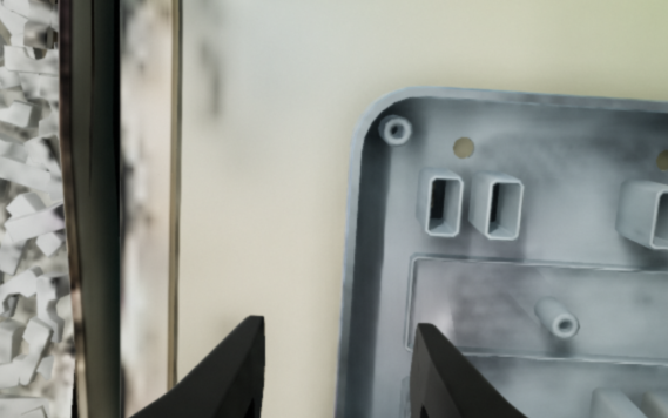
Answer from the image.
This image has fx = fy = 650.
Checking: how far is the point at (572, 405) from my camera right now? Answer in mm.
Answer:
It's about 168 millimetres away.
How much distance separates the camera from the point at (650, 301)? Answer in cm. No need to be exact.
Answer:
Depth: 16 centimetres.
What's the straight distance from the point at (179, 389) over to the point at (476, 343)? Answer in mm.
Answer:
Straight line: 101 millimetres.
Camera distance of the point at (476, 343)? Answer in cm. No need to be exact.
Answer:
Close to 17 centimetres.
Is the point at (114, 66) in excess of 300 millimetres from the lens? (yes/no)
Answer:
No.
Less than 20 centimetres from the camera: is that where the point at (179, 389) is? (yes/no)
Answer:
Yes.
